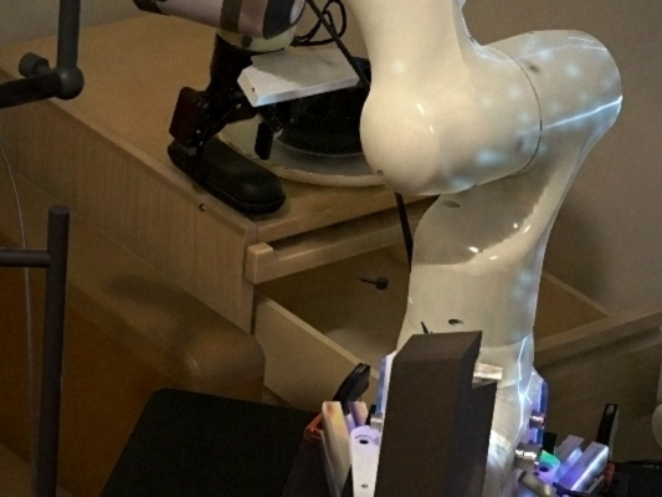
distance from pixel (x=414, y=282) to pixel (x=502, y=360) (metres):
0.1
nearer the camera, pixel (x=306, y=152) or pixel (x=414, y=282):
pixel (x=414, y=282)
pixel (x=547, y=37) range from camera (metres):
2.5
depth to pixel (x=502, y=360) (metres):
2.5
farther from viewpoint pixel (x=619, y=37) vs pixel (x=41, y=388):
pixel (x=619, y=37)
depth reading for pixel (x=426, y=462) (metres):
2.3
